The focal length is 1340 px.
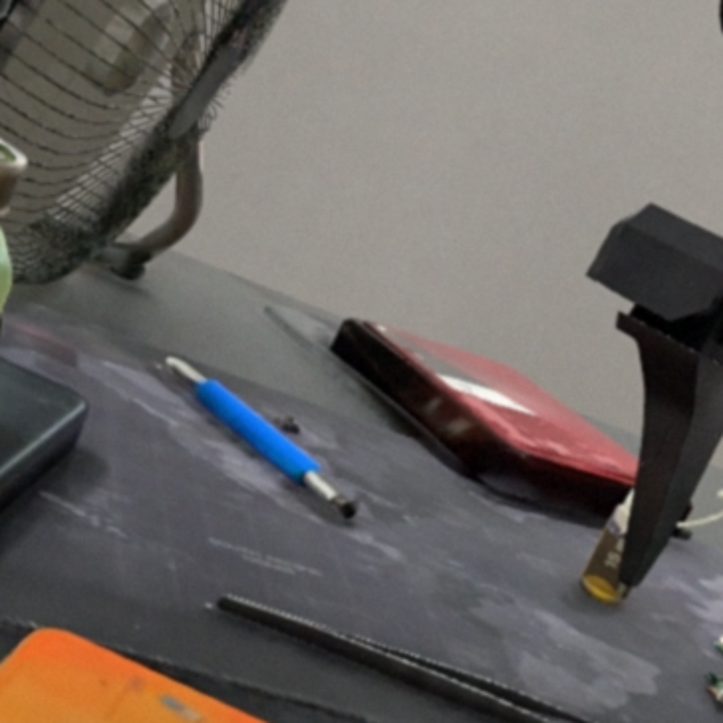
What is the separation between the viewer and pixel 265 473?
0.560 metres

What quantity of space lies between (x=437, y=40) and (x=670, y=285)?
3.965 ft

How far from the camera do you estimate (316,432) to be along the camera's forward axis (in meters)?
0.647

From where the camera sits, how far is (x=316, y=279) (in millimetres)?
1583

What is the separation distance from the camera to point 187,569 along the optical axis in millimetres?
441

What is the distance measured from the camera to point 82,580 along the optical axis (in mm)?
403

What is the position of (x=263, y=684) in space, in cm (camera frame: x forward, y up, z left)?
(38.9, -9.3, 2.8)

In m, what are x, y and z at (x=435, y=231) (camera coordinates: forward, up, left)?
(1.586, 0.155, -0.089)

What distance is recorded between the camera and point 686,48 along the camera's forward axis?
1.561 m

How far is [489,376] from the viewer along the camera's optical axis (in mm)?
796

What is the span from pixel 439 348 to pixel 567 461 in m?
0.155

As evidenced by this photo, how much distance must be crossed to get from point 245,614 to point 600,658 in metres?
0.168

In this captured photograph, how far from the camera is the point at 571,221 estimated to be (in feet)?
5.263

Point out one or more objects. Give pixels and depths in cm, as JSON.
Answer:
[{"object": "electric fan", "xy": [108, 52], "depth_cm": 60.5}, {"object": "flat red case", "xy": [519, 457], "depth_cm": 66.1}]
